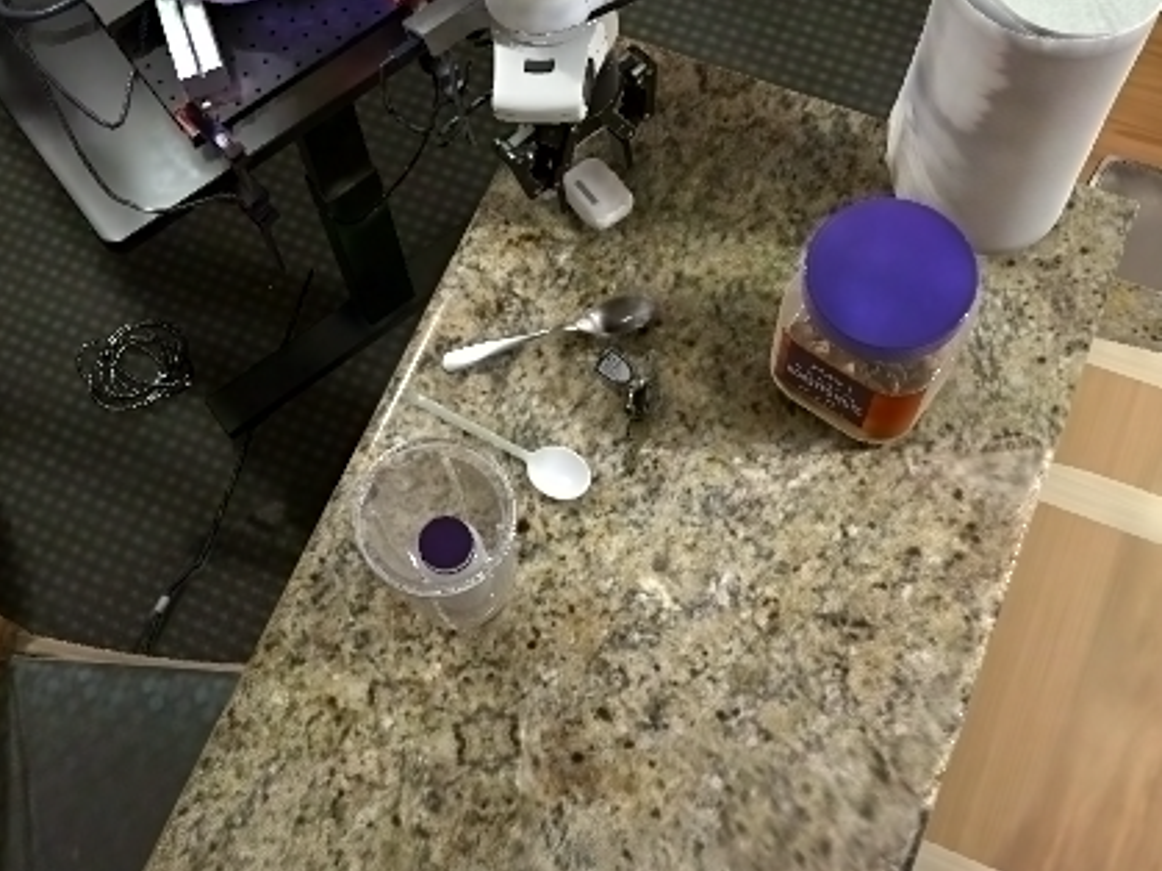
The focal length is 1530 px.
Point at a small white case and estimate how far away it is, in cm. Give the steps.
Location: (594, 178)
Opposite edges: (574, 166), (618, 220)
Apparent span = √((618 − 574)² + (220 − 166)²) = 70 px
Real span ≈ 5.9 cm
Distance = focal length × real span / apparent span = 1530 × 5.9 / 70 = 129.0 cm
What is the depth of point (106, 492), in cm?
226.7
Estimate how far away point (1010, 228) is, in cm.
116.6
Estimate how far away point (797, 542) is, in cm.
113.7
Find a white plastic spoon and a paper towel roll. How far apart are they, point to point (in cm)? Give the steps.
White plastic spoon: at (561, 478), depth ≈ 117.4 cm
Paper towel roll: at (1035, 92), depth ≈ 100.7 cm
Difference across the image ≈ 40.1 cm
Depth difference = 117.4 − 100.7 = 16.7 cm
Straight-line distance = √(difference across the image² + depth difference²) = √(40.1² + 16.7²) = 43.4 cm
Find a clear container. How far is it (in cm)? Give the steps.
Location: (392, 520)
Opposite edges: (387, 585), (501, 470)
Apparent span = √((501 − 387)² + (585 − 470)²) = 162 px
Real span ≈ 10.7 cm
Distance = focal length × real span / apparent span = 1530 × 10.7 / 162 = 101.1 cm
